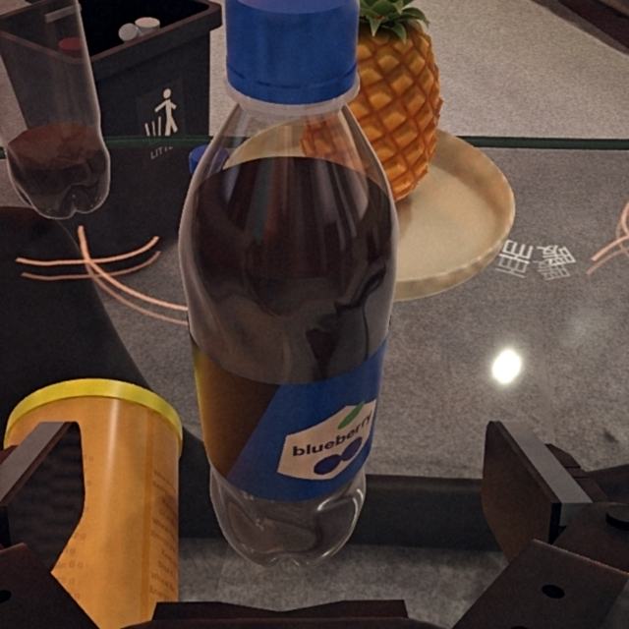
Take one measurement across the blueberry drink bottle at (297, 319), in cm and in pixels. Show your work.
Real size ≈ 5.9 cm
Endpoints: (187, 318), (390, 321)
Apparent size = √((390 − 187)² + (321 − 318)²) = 203 px
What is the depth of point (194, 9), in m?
0.927
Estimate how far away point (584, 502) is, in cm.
10.9
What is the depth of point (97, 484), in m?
0.240
